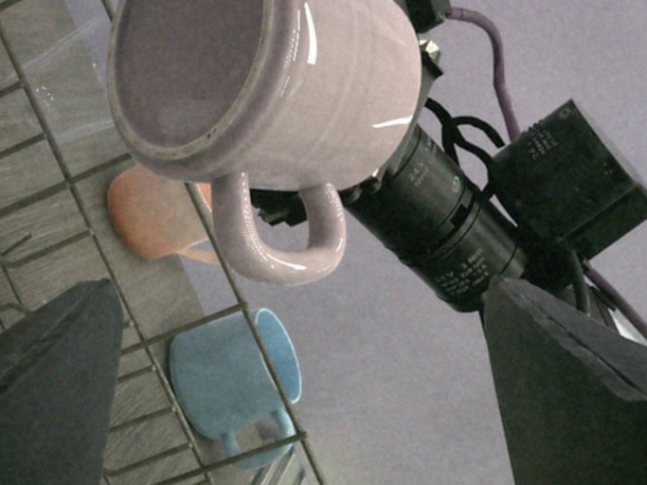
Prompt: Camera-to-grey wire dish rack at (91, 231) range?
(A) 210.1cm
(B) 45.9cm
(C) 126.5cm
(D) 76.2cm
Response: (B)

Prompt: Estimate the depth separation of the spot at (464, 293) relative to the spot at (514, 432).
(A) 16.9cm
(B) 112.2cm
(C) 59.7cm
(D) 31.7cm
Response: (D)

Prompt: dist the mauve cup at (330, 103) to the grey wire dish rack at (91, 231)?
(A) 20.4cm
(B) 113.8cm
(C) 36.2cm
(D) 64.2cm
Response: (A)

